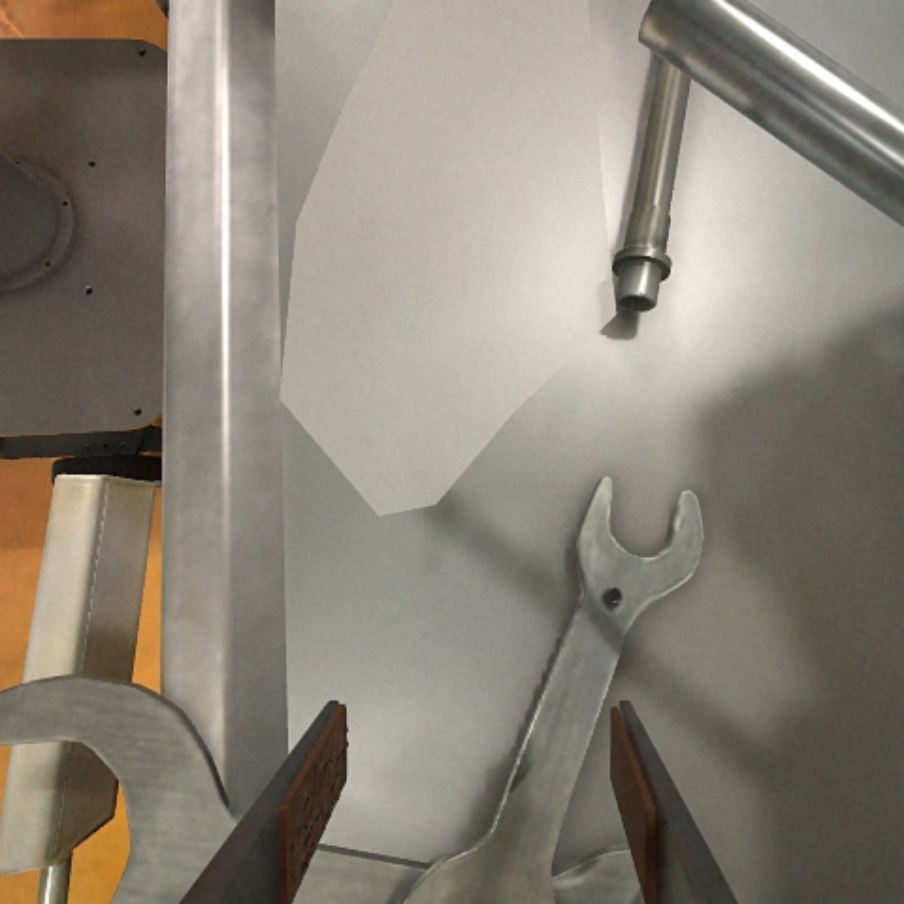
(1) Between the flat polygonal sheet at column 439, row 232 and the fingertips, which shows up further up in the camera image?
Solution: The flat polygonal sheet at column 439, row 232.
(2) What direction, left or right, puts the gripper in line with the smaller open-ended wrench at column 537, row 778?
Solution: right
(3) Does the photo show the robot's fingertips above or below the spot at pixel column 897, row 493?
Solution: Below.
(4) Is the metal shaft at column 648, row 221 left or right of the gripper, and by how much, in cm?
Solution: right 8.0
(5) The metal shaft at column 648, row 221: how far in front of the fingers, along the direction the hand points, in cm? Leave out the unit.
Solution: 11.1
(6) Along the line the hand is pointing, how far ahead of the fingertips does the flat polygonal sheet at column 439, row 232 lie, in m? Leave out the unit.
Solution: 0.128
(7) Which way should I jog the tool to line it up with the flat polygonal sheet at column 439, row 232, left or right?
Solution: left
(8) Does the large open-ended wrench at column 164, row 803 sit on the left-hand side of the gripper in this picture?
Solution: Yes.
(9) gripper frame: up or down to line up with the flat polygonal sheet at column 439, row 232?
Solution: up
